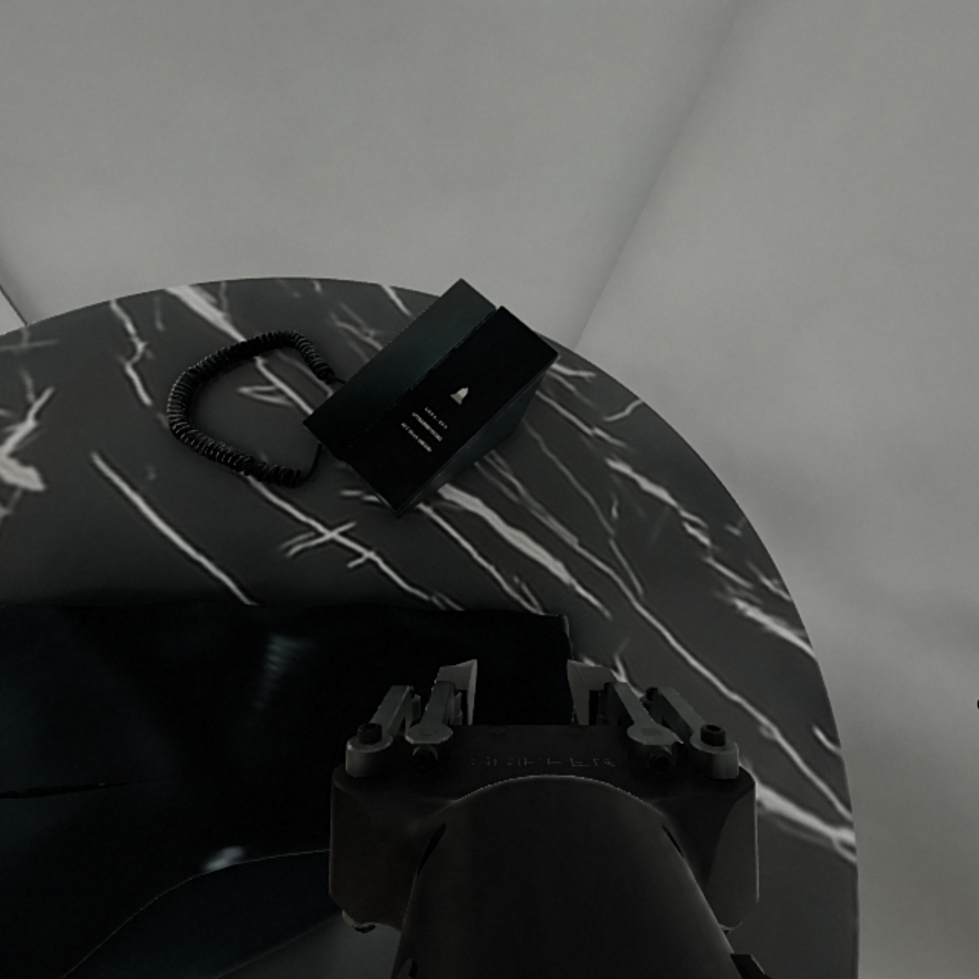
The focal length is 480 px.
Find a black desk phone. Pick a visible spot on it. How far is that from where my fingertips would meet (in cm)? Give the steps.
Where the fingertips would meet: pixel (522, 668), depth ~ 22.2 cm
Black desk phone: pixel (401, 476), depth ~ 39.1 cm
Ahead = object depth - fingertip depth = 39.1 - 22.2 = 16.9 cm
Right of the fingertips ~ -9.0 cm
Down from the fingertips ~ -9.2 cm
Total distance = sqrt(ahead**2 + right**2 + down**2) = sqrt(16.9**2 + (-9.0)**2 + (-9.2)**2) = 21.2 cm
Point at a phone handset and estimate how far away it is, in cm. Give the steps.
Pixel: (404, 369)
Opposite edges: (321, 442), (476, 290)
Span in the image = sqrt((476 - 321)**2 + (442 - 290)**2) = 217 px
Real span ~ 18.9 cm
Distance from the camera = focal length * real span / span in the image = 480 * 18.9 / 217 = 41.8 cm
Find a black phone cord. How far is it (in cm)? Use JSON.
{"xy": [280, 338], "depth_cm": 46.1}
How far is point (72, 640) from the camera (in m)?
0.278
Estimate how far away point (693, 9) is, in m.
0.625
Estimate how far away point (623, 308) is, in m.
0.956
